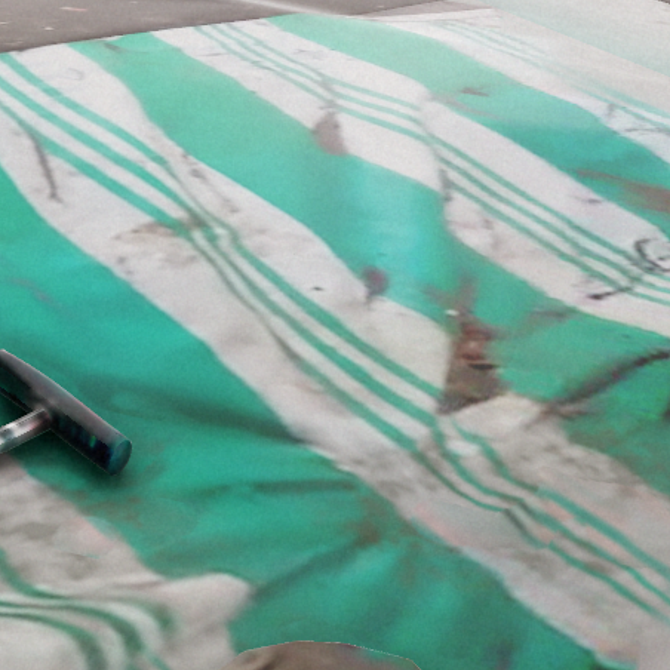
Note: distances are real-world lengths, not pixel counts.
(1) Report the point-to-point distance between pixel x=65, y=608 and pixel x=131, y=282.
Solution: 7.1 in
(2) Which one is closer to the lens, pixel x=163, y=623 or pixel x=131, y=282, in this image?
Solution: pixel x=163, y=623
(3) Would you say pixel x=553, y=611 lies more than 10 in from where the camera is?
Solution: yep
(4) Is it more than 20 in from the camera to pixel x=65, y=608?
Solution: nope
(5) Nearer to camera: pixel x=523, y=76, or pixel x=396, y=541?
Solution: pixel x=396, y=541
(6) distance from pixel x=553, y=611 to pixel x=163, y=623?
Solution: 4.7 in
(7) Let me know the depth of pixel x=263, y=282.
Solution: 21.3 in
